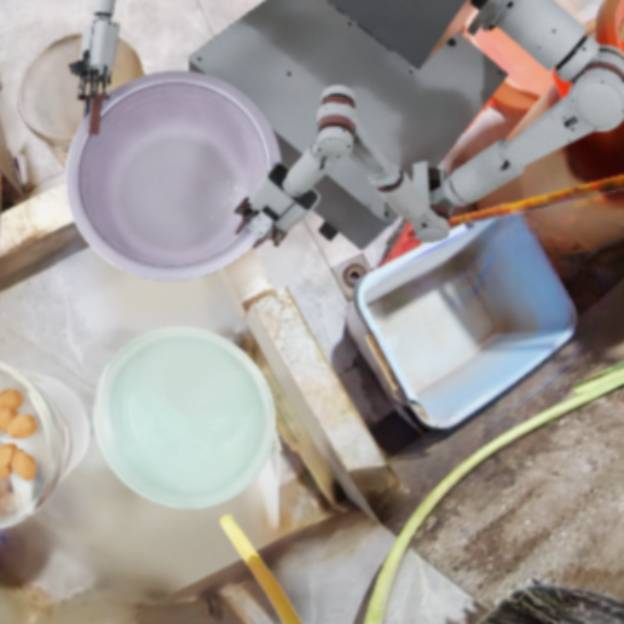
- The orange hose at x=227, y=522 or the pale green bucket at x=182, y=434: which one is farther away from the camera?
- the pale green bucket
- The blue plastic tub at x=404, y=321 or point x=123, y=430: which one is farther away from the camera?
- the blue plastic tub at x=404, y=321
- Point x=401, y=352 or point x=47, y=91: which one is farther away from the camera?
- point x=401, y=352
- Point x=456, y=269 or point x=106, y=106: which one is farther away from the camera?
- point x=456, y=269
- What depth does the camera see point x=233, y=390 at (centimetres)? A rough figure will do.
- roughly 86 centimeters
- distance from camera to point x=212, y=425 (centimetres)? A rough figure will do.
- roughly 84 centimeters
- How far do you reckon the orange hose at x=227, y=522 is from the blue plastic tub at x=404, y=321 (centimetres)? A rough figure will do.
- roughly 84 centimeters
